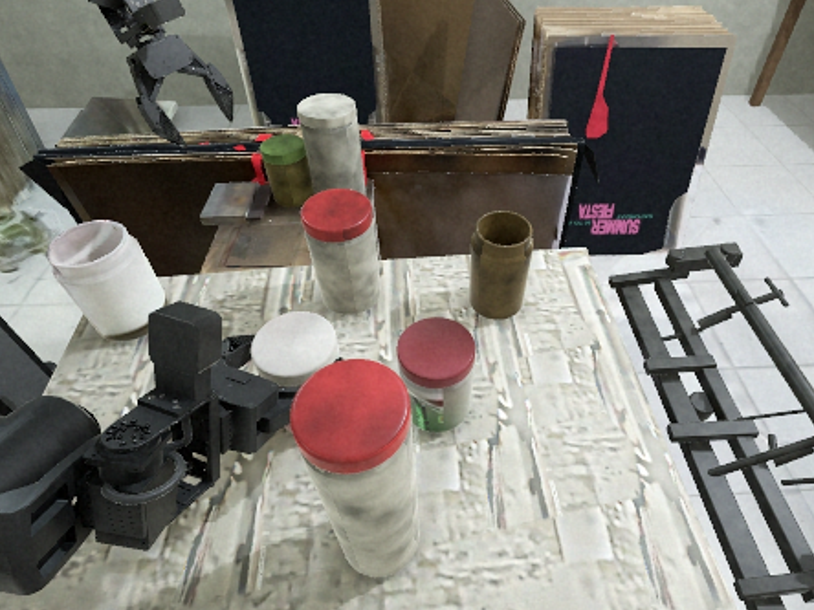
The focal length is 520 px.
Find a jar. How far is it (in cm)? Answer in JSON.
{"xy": [371, 436], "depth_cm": 36.5}
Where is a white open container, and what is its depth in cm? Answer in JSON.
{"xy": [99, 251], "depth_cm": 74.4}
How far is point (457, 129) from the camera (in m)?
1.179
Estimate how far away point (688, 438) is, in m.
0.693
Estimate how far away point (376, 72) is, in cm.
233.8
